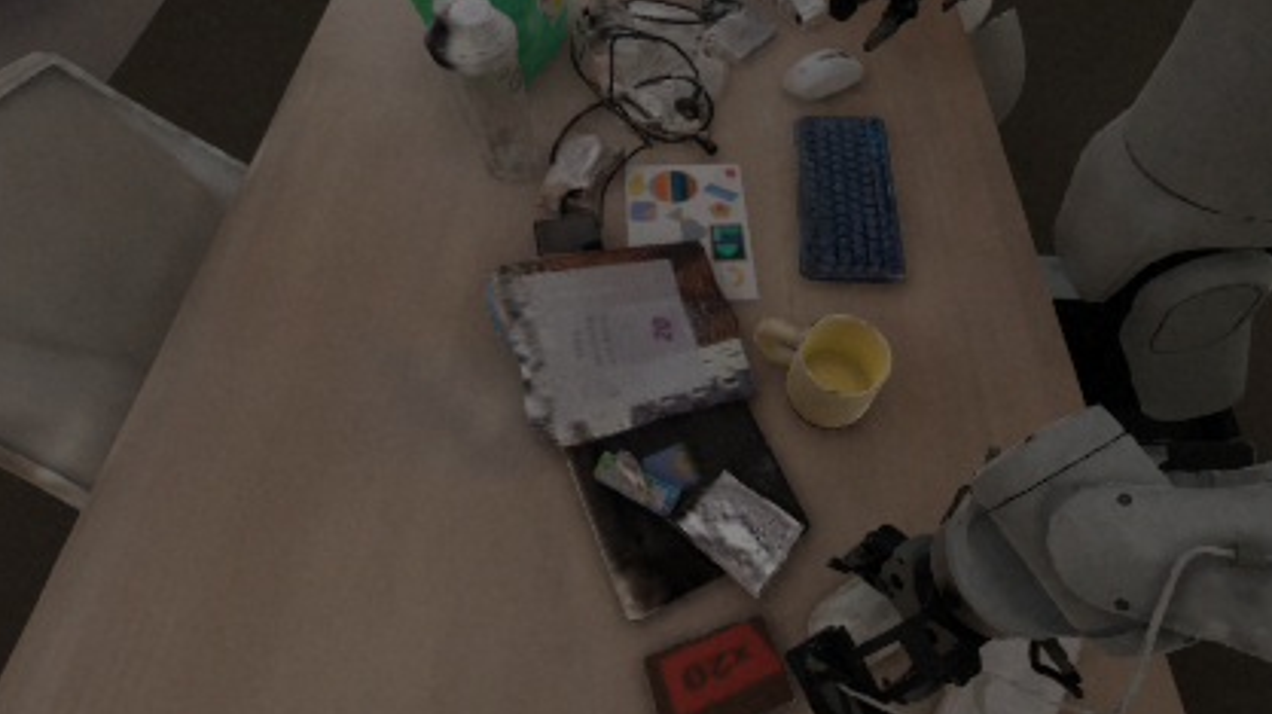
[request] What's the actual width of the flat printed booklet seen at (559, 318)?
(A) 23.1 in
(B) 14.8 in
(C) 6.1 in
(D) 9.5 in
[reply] D
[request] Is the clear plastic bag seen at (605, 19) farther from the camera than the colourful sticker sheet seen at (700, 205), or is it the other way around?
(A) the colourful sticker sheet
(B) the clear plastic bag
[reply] B
